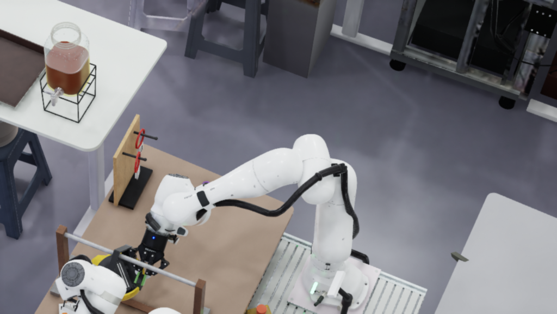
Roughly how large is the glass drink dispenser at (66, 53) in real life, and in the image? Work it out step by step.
True size ≈ 26.2 cm
Edges: (66, 21), (66, 95)
Size in the image = 95 - 21 = 74 px
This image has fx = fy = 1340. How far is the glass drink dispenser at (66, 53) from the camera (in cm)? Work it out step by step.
Distance from the camera = focal length * true size / size in the image = 1340 * 26.2 / 74 = 474.4 cm
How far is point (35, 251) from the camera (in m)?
5.359
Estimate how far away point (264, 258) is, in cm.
439.7
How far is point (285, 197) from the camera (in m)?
5.624
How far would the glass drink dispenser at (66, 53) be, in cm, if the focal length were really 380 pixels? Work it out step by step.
Distance from the camera = focal length * true size / size in the image = 380 * 26.2 / 74 = 134.5 cm
